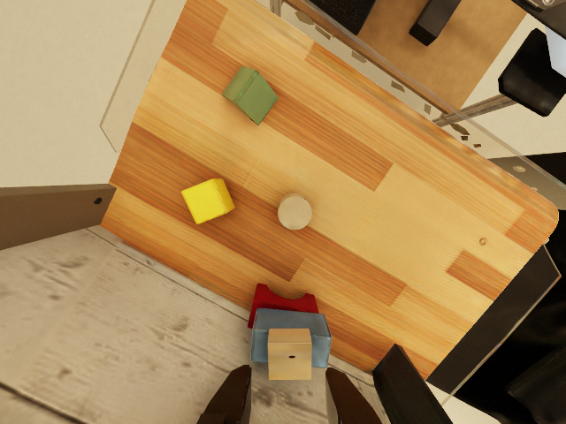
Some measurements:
Operator: Nearer to the end effector: the red arch block at column 264, row 300 or the green block at column 260, row 96? Reply in plain English.
Robot: The red arch block is closer.
Operator: fingertips to the point at column 395, row 126, forward component along the tool axis only in cm? Reply in plain English.
Robot: Close to 4.3 cm.
Operator: Along the viewing direction, how far away is the yellow cube in cm? Reply in plain English.
Robot: 16.2 cm, roughly.
Operator: Depth estimate for the natural wood block at column 284, row 364, please. Use cm. Reply in plain English.
Robot: Roughly 13.9 cm from the viewpoint.
Operator: how much do i slide the jaws over and up or down so they're lined up on the natural wood cylinder
Use cm. Reply in plain English.
Robot: Needs 0.4 cm right and 10.1 cm up to point at the natural wood cylinder.
Operator: How far must I translate sideways so my jaws align with the natural wood block at column 284, row 364 in cm? Reply in plain English.
Robot: Roughly 0.2 cm left.
Operator: What's the z-distance of the point at column 159, row 162 from the camera in cm? Reply in plain English.
Robot: Roughly 18.7 cm from the viewpoint.
